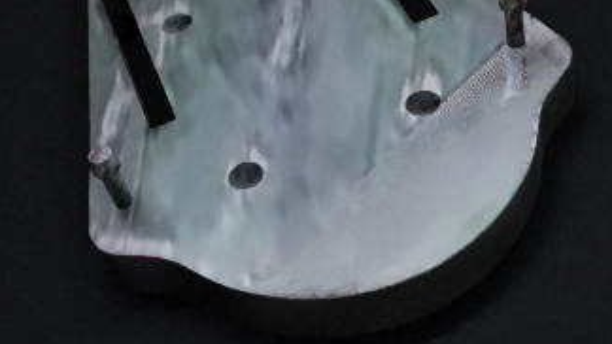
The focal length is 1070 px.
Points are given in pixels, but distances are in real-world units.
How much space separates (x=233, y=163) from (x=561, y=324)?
130 mm

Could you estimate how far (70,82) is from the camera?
1.568 feet

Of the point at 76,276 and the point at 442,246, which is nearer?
the point at 442,246

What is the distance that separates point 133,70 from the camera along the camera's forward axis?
47.4 centimetres

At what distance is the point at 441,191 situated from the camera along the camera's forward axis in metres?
0.36

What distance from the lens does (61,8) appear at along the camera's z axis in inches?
20.36

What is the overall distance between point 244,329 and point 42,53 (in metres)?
0.20

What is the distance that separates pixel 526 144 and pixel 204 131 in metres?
0.12

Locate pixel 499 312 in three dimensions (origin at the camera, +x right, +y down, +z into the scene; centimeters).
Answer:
(6.4, 4.6, 35.1)

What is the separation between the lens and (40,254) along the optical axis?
41.1 cm

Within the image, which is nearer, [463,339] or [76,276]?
[463,339]

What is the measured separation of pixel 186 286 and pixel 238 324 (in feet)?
0.08

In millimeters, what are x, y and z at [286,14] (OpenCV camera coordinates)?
(-8, -65, 443)

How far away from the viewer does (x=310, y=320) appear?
35.2 cm

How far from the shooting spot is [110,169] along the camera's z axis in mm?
370

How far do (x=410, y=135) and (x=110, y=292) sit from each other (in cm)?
12.4

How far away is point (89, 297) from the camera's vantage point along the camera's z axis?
39.2 centimetres

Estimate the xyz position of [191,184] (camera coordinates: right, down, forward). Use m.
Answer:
(-0.041, 0.004, 0.388)

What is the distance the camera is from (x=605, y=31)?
430mm

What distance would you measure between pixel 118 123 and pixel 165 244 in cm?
6.9
